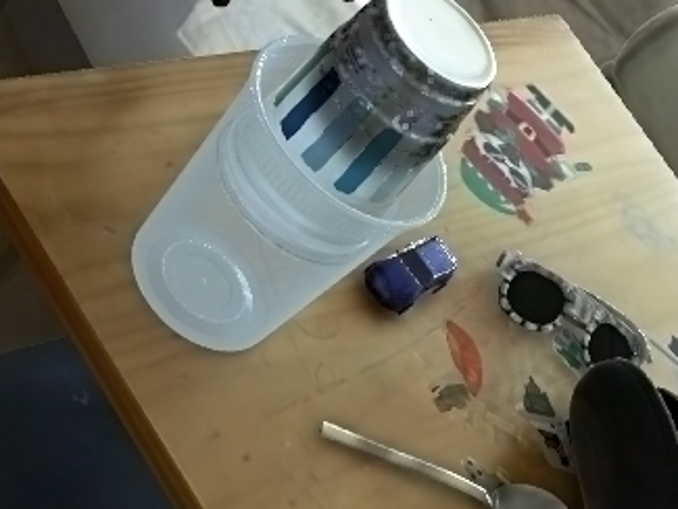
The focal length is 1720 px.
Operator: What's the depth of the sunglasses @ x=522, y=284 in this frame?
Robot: 42.5 inches.
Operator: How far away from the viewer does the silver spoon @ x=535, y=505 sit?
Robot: 38.1 inches.
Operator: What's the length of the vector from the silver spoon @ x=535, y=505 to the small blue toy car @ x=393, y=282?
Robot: 6.0 inches.
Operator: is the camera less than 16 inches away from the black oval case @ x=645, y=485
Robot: No.
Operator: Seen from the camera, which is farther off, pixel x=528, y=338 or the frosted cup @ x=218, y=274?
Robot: Pixel x=528, y=338.
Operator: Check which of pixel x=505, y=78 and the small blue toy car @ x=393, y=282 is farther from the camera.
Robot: Pixel x=505, y=78.
